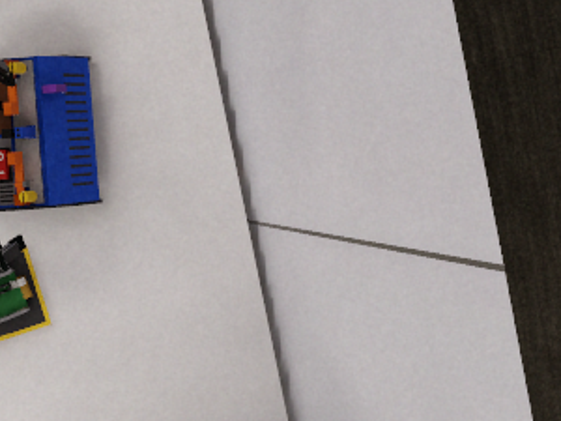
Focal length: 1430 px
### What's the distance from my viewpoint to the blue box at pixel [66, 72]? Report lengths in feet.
6.2 feet

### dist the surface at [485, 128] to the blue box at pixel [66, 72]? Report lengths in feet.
4.0 feet

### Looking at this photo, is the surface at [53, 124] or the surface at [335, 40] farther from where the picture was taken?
the surface at [53, 124]

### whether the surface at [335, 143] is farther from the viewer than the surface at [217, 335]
nope

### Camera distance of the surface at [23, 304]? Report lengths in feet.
6.5 feet

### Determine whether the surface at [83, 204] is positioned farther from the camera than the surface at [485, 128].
nope

